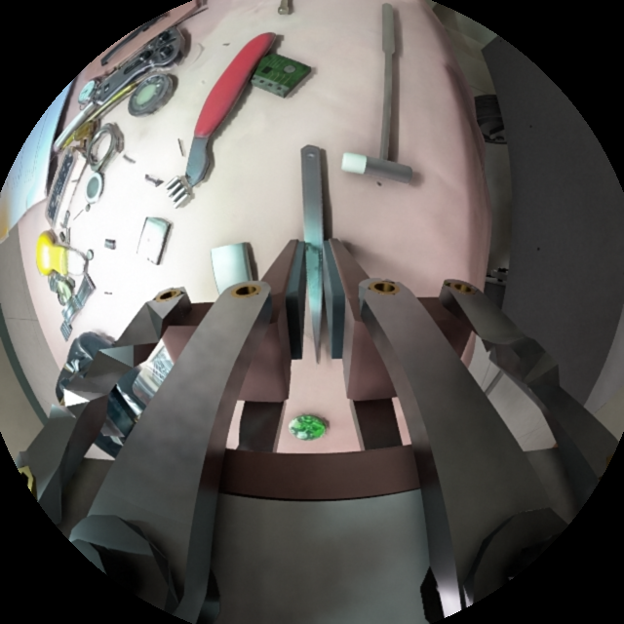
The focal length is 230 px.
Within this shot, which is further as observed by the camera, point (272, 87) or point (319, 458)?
point (272, 87)

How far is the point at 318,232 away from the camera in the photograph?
10.2 cm

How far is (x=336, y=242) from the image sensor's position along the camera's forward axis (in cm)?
9.5

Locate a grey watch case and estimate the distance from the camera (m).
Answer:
(148,109), 0.072 m

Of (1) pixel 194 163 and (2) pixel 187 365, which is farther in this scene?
(1) pixel 194 163

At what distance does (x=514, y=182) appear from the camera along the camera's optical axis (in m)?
0.20

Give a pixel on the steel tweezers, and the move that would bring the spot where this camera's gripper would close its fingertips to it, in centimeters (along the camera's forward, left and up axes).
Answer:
(309, 215), offset (-0.6, 0.2, 2.1)

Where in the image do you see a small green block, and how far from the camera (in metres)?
(278, 73), 0.071 metres

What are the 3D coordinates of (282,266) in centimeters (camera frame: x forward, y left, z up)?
(6.9, 0.9, 1.4)

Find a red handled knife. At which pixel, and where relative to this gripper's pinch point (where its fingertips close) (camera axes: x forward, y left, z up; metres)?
[211, 108], offset (-0.031, 0.052, 0.078)

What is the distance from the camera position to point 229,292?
0.139 feet

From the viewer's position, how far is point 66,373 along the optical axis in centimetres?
13.0

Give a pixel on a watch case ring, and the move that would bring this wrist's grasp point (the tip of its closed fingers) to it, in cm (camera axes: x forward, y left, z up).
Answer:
[96, 166], offset (-2.5, 14.4, 7.3)

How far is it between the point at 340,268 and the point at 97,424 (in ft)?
0.22

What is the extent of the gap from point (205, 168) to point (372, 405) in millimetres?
124

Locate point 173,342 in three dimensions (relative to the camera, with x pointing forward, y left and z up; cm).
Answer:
(4.3, 3.0, -0.7)

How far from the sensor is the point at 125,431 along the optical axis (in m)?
0.12

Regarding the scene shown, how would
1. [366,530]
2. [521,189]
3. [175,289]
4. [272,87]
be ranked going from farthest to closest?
[521,189]
[272,87]
[175,289]
[366,530]

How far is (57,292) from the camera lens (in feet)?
0.38

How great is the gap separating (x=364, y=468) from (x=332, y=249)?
79mm

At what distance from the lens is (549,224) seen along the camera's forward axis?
156 mm

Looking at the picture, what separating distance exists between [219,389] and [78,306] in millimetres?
200

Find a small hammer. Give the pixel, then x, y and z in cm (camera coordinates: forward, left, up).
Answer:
(396, 169), at (8.6, -3.9, 6.5)
